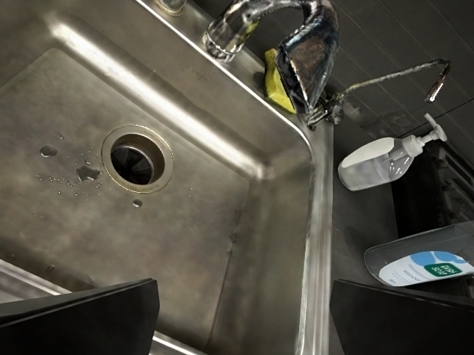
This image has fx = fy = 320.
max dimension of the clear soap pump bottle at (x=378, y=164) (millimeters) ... 112
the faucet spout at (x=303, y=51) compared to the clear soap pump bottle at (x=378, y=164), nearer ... faucet spout
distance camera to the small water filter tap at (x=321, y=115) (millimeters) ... 557
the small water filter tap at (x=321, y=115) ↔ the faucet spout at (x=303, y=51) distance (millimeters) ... 342
